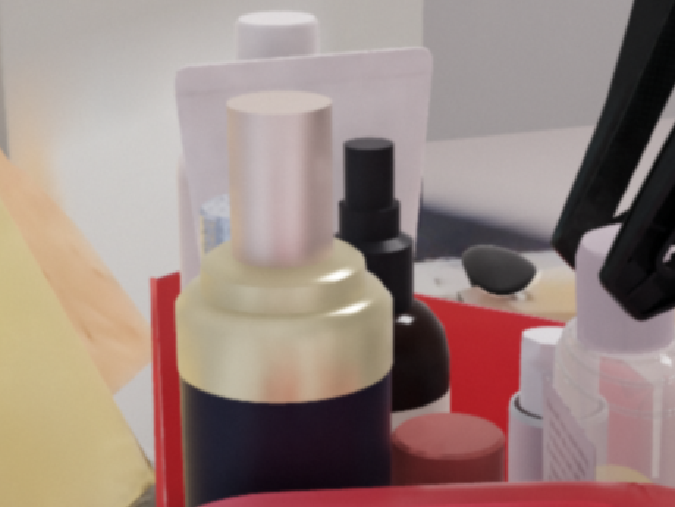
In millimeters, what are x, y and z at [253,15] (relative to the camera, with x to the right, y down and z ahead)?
(-26, -72, 530)

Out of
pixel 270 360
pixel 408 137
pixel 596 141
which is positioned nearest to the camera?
pixel 270 360

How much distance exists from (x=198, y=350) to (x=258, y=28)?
173 millimetres

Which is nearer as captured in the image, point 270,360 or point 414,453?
point 270,360

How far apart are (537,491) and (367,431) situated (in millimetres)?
41

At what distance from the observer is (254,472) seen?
36.7 cm

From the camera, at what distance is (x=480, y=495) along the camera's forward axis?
0.349 meters

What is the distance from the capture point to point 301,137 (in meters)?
0.358

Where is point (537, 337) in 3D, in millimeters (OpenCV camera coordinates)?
(51, 21, 443)

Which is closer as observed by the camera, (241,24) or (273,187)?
(273,187)

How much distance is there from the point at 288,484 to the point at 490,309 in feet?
0.761

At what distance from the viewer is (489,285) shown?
1.613m

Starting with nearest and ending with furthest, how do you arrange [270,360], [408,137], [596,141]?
[270,360] < [596,141] < [408,137]

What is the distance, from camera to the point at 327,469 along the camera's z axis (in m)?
0.368

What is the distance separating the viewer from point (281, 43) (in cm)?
51.5

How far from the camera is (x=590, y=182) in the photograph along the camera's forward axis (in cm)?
38.0

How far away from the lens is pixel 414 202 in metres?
0.502

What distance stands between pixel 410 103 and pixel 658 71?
0.128m

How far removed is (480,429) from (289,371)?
57 millimetres

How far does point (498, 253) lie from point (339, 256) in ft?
4.283

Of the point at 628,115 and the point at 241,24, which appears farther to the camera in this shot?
the point at 241,24

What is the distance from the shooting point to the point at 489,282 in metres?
1.616

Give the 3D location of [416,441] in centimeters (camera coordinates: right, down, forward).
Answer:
(1.7, 4.2, 38.9)
